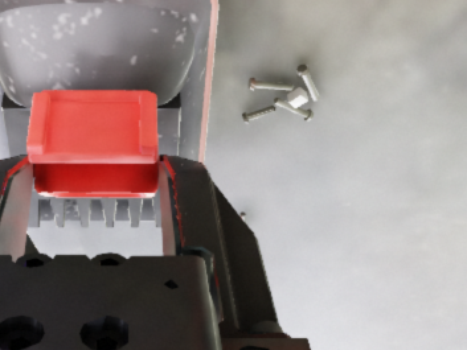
Query: Could you tell me whether the red latch button at (118, 148) would fit into a gap 6 cm wide?
Result: Yes
